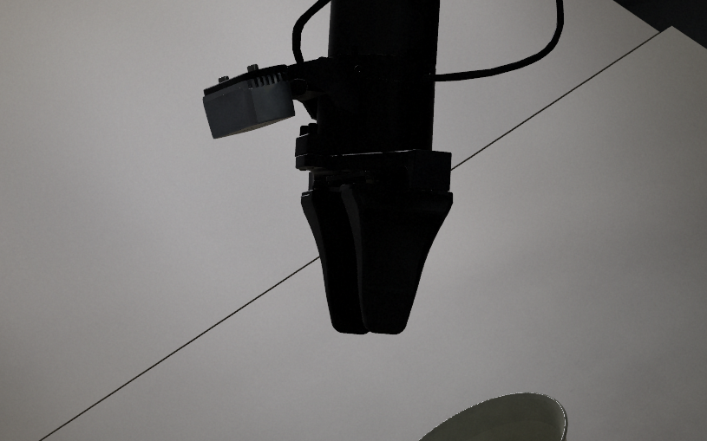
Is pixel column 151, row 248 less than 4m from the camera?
yes

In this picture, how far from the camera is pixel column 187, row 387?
about 2.04m

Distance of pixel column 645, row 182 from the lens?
about 1.93m

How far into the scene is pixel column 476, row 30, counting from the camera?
about 2.33m

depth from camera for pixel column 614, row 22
about 2.19m

